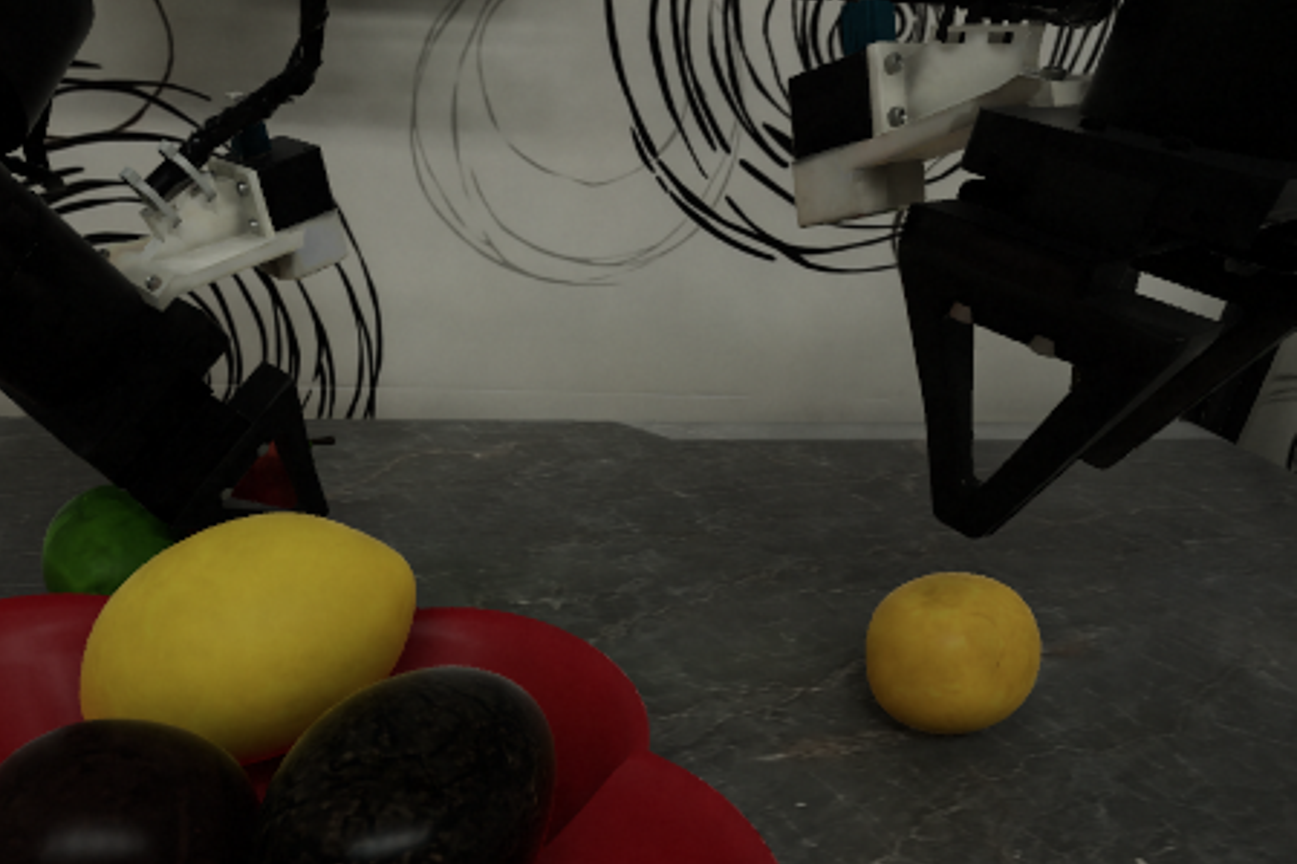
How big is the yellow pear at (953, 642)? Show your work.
Actual size ≈ 5.3 cm
Edges: (953, 572), (953, 733)
Size in pixels = 733 - 572 = 161 px
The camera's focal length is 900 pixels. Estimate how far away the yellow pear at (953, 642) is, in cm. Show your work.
Depth = focal length · actual size / size in pixels = 900 · 5.3 / 161 = 29.6 cm
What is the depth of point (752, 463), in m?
0.527
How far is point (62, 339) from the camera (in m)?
0.298
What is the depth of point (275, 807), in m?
0.180
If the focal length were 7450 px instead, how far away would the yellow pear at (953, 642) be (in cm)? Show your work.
Depth = focal length · actual size / size in pixels = 7450 · 5.3 / 161 = 245.2 cm
